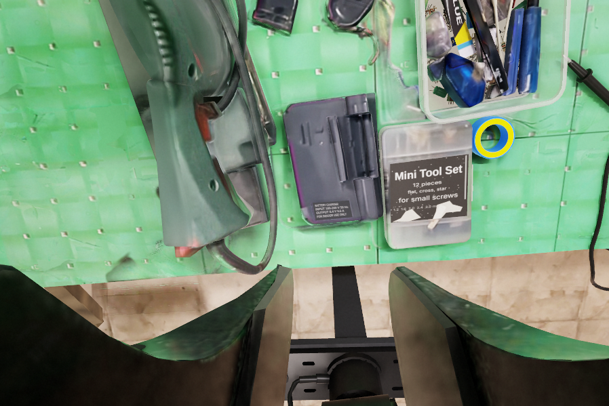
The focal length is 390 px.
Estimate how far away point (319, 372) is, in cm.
48.0
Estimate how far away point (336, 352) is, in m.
0.47
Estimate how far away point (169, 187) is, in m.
0.29
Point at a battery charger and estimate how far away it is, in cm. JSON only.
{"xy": [352, 193], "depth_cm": 39.4}
